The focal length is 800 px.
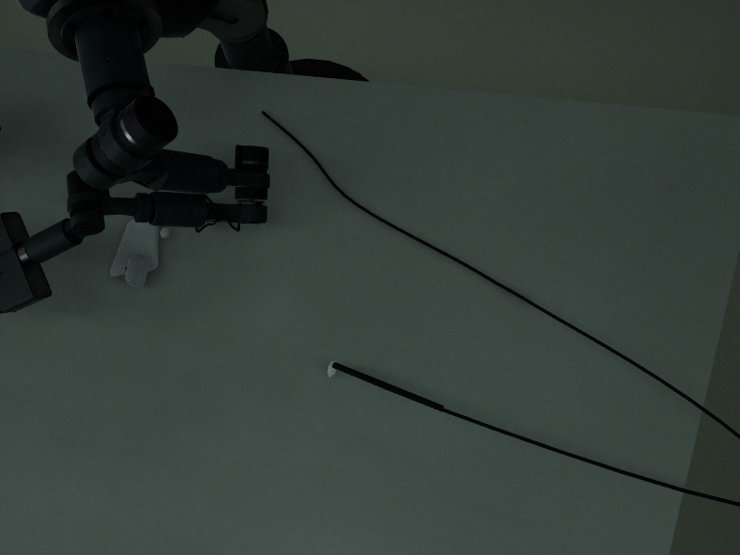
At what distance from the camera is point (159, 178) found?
49.88 inches

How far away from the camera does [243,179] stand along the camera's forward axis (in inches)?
55.80

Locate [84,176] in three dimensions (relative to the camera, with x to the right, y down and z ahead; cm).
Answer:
(-41.6, -14.7, 117.0)

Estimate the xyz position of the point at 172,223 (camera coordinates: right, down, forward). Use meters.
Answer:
(-0.337, -0.093, 1.372)

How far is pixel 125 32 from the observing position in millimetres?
1176

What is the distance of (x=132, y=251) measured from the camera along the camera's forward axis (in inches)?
59.33

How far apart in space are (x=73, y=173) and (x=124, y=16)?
276mm

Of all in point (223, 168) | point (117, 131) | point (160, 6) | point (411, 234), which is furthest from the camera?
point (411, 234)

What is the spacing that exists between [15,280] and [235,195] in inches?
15.55

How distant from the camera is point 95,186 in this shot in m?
1.183

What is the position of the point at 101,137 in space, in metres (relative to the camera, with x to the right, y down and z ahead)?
(-0.377, -0.197, 1.128)

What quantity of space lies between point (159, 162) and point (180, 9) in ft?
0.852

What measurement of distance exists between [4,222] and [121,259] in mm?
233

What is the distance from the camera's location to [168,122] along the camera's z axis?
3.729ft

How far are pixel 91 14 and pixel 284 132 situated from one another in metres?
0.491

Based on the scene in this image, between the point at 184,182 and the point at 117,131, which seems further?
the point at 184,182

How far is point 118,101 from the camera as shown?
3.710 feet

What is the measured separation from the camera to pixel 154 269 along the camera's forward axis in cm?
150.4

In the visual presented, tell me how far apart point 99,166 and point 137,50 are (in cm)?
18.1

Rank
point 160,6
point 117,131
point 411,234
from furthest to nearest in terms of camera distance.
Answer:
point 411,234
point 160,6
point 117,131

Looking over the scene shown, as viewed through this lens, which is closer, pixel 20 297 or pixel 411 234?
pixel 20 297

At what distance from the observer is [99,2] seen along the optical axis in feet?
3.783

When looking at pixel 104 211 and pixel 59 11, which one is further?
pixel 104 211
